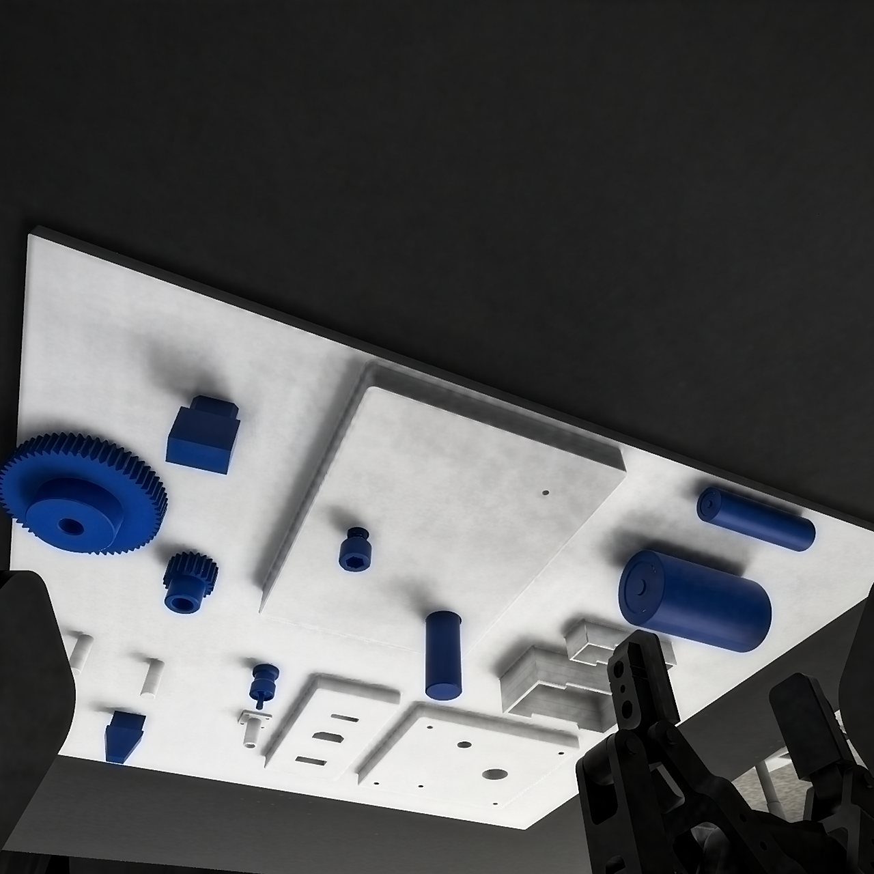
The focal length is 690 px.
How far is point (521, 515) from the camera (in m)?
0.277
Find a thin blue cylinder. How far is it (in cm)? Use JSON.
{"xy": [771, 524], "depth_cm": 28.3}
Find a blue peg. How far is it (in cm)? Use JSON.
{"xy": [440, 674], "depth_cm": 29.9}
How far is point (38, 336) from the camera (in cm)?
23.5
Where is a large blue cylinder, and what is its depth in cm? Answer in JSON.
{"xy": [646, 590], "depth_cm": 30.1}
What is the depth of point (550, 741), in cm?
42.9
